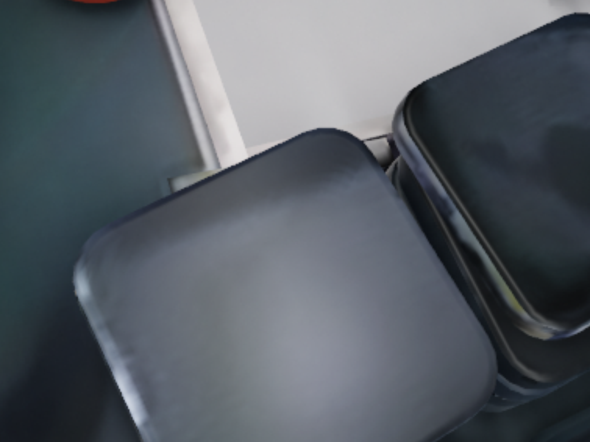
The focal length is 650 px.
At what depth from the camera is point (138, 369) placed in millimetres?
212

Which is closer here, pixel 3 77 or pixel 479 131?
pixel 479 131

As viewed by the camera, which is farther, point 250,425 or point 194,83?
point 194,83

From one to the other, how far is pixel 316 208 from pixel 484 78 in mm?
99

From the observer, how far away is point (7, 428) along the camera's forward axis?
27.7 cm

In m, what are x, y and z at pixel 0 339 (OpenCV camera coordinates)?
(-0.127, 0.051, 0.287)

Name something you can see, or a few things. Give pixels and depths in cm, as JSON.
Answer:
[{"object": "dark cover", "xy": [553, 127], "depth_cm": 26.7}]

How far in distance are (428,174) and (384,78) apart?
3.79 inches

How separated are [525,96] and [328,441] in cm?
16.2

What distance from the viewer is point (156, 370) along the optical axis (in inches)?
8.34

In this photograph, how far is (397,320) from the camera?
0.223 m

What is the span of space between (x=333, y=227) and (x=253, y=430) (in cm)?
7.3

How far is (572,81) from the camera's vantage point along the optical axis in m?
0.275

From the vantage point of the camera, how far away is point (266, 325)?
0.219 metres

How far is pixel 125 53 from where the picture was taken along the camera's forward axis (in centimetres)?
33.6

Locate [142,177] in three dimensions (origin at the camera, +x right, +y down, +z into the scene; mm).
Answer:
(-73, -21, 316)

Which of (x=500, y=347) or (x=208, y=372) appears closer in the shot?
(x=208, y=372)

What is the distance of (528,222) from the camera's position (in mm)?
253
